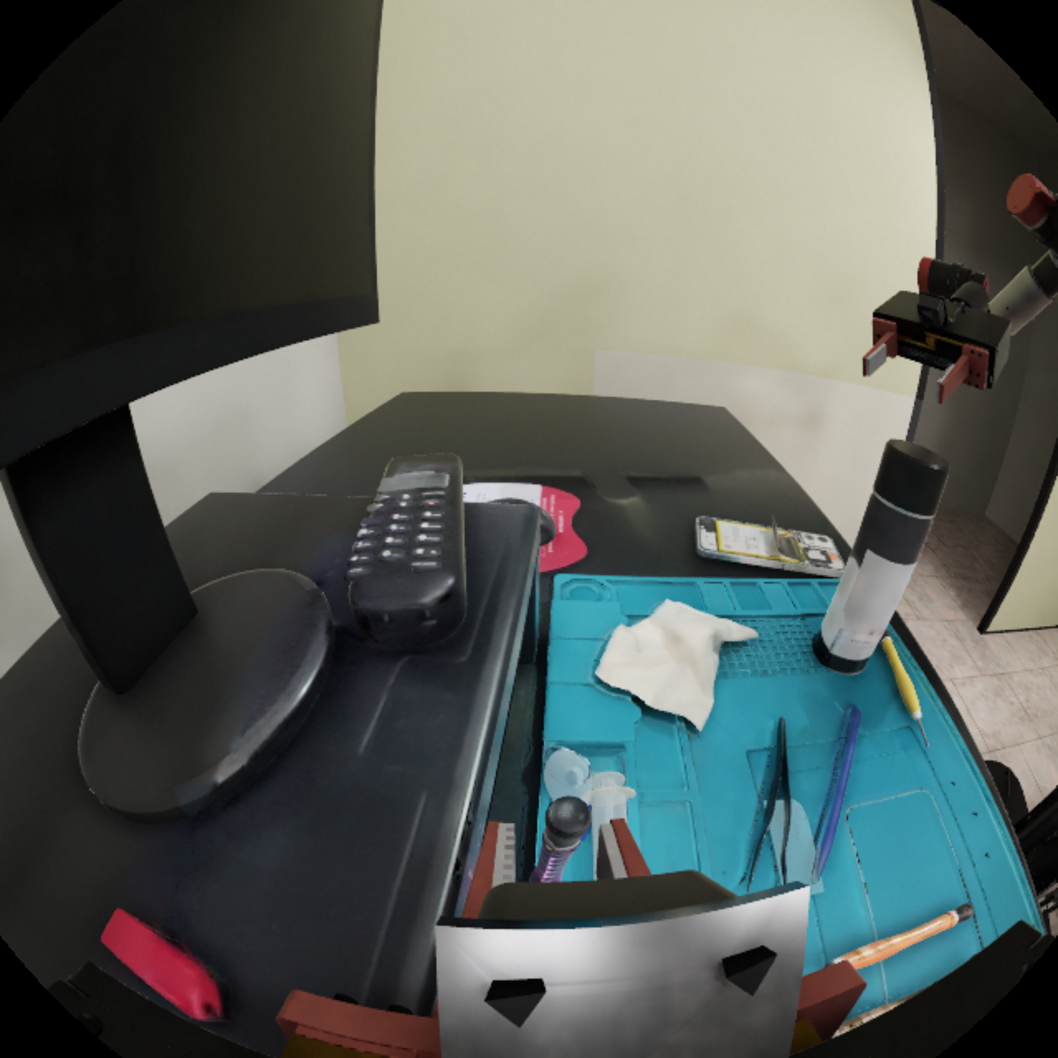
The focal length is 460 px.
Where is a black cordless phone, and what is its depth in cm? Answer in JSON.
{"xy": [384, 572], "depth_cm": 17.7}
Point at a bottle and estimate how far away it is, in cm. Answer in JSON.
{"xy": [868, 576], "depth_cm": 24.3}
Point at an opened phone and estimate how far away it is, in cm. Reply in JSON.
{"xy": [723, 536], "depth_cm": 44.4}
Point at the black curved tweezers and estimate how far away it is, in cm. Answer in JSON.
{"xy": [779, 771], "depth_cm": 20.7}
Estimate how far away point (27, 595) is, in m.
0.306
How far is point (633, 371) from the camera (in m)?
0.968
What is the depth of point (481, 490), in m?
0.553
